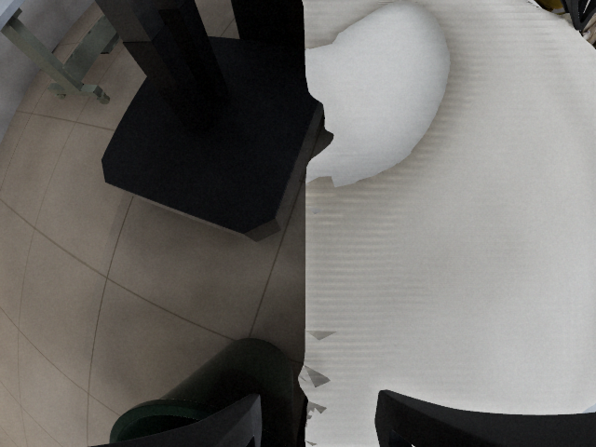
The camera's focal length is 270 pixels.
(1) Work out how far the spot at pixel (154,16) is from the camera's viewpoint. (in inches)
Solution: 12.3
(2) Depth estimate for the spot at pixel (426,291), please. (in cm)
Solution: 9.5
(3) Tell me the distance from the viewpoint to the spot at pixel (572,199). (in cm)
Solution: 9.9
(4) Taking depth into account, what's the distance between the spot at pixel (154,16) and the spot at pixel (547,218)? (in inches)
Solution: 21.8
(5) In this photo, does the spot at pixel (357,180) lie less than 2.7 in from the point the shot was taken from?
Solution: No
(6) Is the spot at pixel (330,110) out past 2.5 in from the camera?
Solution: Yes
